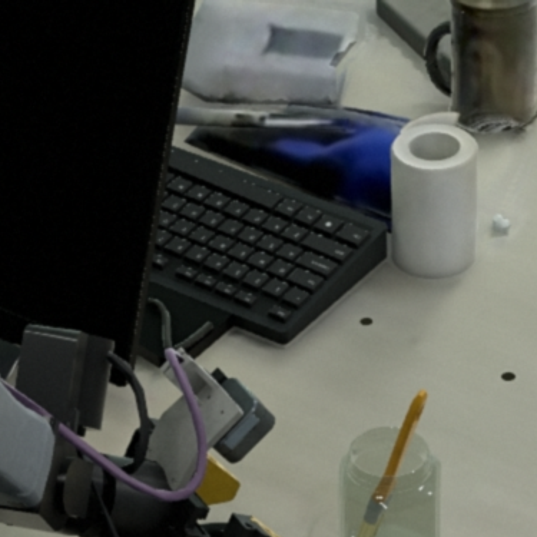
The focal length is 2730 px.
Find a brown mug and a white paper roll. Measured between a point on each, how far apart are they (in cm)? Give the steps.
Brown mug: at (494, 83), depth ≈ 225.4 cm
White paper roll: at (421, 239), depth ≈ 211.9 cm
Difference across the image ≈ 15.8 cm
Depth difference = 225.4 − 211.9 = 13.5 cm
Straight-line distance = √(difference across the image² + depth difference²) = √(15.8² + 13.5²) = 20.8 cm
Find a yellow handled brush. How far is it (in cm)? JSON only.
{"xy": [393, 470], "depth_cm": 181.4}
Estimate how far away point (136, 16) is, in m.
1.85
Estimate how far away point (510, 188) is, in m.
2.23
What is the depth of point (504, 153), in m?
2.27
